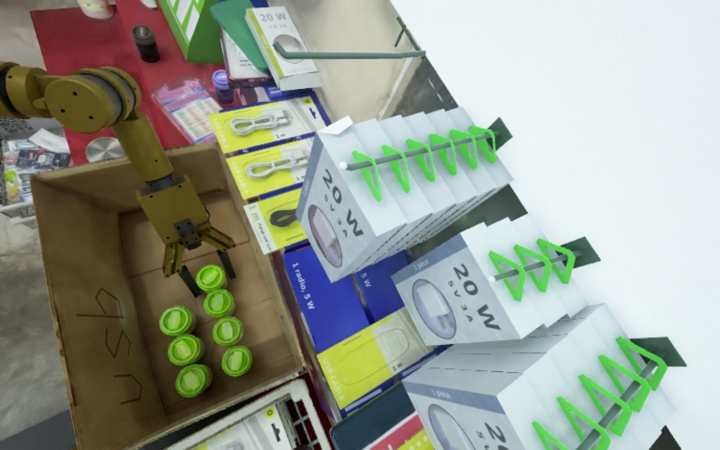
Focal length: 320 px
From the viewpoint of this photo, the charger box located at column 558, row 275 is 29 cm away.
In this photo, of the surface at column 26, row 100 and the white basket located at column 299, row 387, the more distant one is the white basket located at column 299, row 387.
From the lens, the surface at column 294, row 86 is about 61 cm away.
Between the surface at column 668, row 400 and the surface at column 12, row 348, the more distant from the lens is the surface at column 12, row 348.
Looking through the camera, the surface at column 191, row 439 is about 47 cm away.
